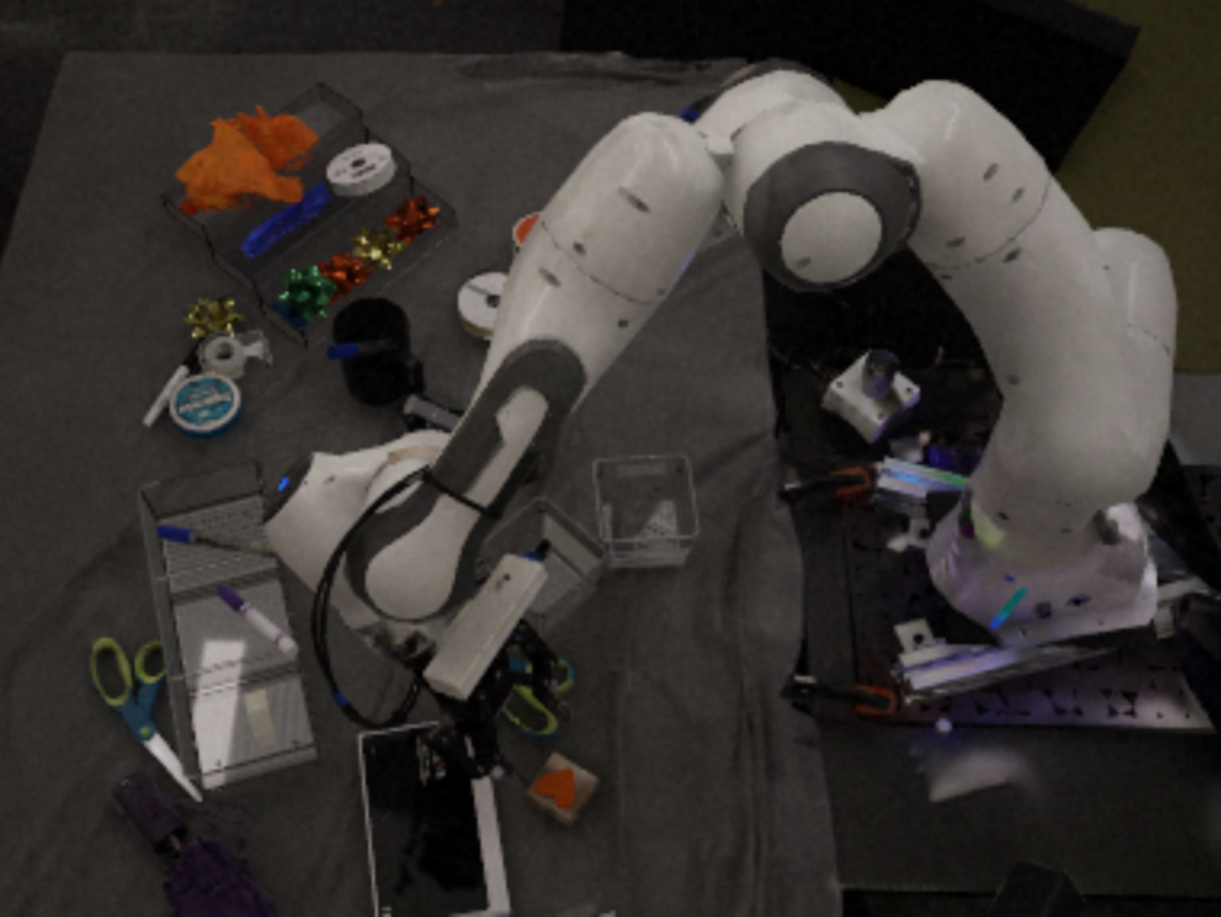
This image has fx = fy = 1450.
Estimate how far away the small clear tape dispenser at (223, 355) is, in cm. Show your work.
Physical span ≈ 7.9 cm
Endpoints: (198, 355), (268, 355)
Span in pixels = 268 - 198 = 70 px
Distance from the camera = focal length * physical span / span in pixels = 1450 * 7.9 / 70 = 163.6 cm
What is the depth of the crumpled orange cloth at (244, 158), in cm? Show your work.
Physical span ≈ 14.8 cm
Endpoints: (179, 168), (307, 149)
Span in pixels = sqrt((307 - 179)^2 + (168 - 149)^2) = 129 px
Distance from the camera = focal length * physical span / span in pixels = 1450 * 14.8 / 129 = 166.4 cm
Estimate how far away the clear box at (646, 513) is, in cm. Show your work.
Physical span ≈ 11.6 cm
Endpoints: (642, 455), (650, 567)
Span in pixels = sqrt((650 - 642)^2 + (567 - 455)^2) = 112 px
Distance from the camera = focal length * physical span / span in pixels = 1450 * 11.6 / 112 = 150.2 cm
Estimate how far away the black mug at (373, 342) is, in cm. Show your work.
Physical span ≈ 12.2 cm
Endpoints: (360, 298), (392, 403)
Span in pixels = sqrt((392 - 360)^2 + (403 - 298)^2) = 110 px
Distance from the camera = focal length * physical span / span in pixels = 1450 * 12.2 / 110 = 160.8 cm
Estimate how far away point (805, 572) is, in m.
1.518
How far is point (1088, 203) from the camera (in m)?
1.830
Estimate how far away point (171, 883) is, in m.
1.314
